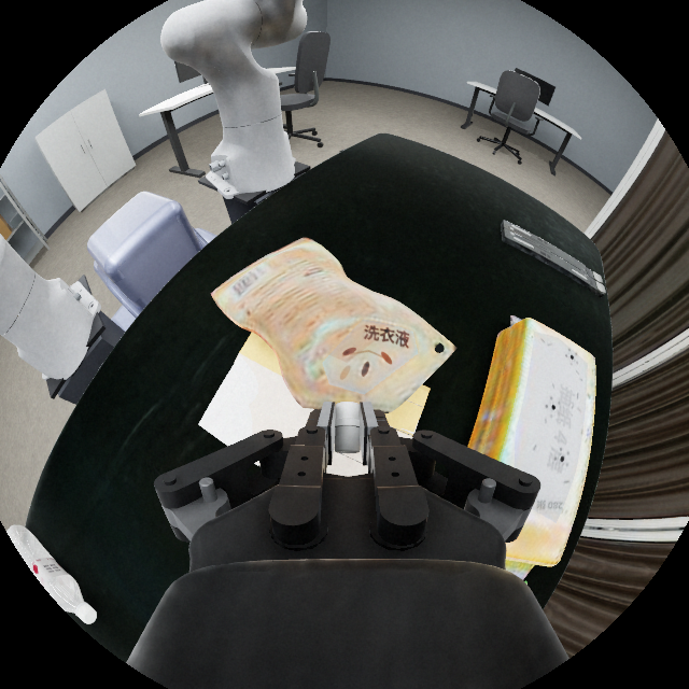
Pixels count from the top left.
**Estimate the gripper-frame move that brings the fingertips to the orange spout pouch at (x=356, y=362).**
Right: 0.006 meters, up: 0.031 meters and forward: 0.020 meters

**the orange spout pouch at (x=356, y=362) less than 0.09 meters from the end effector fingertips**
Yes

